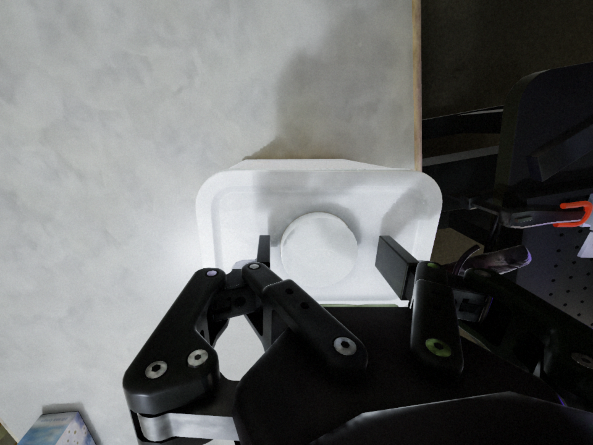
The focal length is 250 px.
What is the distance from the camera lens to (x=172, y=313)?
3.26 inches

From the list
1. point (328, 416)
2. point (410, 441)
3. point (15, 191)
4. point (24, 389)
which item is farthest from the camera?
point (24, 389)

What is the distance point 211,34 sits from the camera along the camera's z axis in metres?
0.260

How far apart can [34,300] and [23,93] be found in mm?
282

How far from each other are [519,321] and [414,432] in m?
0.092

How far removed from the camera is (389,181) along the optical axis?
0.165 m

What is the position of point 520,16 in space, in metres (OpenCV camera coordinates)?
(0.779, -0.728, 0.971)

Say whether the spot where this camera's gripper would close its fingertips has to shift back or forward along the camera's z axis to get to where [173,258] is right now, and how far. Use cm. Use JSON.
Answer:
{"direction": "forward", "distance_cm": 16.8}

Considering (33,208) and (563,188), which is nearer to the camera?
(33,208)

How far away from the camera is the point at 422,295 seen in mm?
94

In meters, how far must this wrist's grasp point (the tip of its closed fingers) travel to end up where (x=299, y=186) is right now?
0.042

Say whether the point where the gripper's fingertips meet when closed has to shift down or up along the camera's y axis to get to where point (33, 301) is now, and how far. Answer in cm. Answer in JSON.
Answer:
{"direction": "down", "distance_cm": 10.0}

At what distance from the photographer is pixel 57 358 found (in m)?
0.377

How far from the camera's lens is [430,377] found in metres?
0.069

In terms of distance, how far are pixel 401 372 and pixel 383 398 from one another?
1.0cm

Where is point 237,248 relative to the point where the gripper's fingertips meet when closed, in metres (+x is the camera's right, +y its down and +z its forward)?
(-0.058, 0.003, 0.001)

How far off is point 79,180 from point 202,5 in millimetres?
244

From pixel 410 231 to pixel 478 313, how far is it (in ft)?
0.232

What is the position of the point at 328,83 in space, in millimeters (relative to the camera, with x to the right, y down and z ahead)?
(33, -156, 289)

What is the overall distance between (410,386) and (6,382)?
64.5cm

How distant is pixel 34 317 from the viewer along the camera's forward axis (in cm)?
34.8

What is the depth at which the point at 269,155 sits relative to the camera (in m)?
0.307

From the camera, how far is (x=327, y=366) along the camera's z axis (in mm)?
67

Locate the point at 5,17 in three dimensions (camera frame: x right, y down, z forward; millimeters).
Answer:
(-297, -209, 233)

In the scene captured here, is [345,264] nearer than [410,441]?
No

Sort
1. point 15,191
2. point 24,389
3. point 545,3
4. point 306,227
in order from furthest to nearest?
point 545,3, point 24,389, point 15,191, point 306,227

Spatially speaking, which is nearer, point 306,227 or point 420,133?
point 306,227
